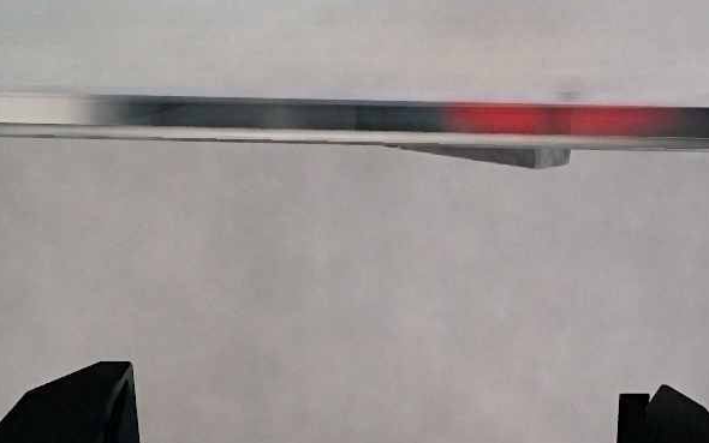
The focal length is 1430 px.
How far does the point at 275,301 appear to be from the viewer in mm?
880

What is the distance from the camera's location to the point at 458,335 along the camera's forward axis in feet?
2.90

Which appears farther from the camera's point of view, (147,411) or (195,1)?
(147,411)

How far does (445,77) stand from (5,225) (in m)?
0.73

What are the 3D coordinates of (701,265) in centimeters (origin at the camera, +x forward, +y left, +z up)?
(87.7, -21.5, -2.8)

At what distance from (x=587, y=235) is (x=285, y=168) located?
189mm

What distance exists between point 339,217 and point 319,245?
2.1 centimetres

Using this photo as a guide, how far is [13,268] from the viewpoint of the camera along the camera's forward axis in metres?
0.88

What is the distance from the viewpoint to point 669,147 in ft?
0.47

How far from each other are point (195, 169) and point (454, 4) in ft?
2.29

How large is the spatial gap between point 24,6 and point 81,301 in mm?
719

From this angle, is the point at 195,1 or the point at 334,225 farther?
the point at 334,225

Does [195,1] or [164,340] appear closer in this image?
[195,1]

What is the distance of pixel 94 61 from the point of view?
0.579 feet

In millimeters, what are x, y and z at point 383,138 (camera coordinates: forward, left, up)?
(144, -3, 8)

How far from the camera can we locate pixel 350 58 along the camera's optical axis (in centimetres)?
17.6

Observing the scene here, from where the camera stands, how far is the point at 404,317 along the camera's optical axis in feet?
2.89

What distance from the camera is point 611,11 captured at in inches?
6.91

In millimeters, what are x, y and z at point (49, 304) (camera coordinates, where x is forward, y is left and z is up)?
(879, 184, -50)

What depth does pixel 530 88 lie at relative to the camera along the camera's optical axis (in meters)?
0.18

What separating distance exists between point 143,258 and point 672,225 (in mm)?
324
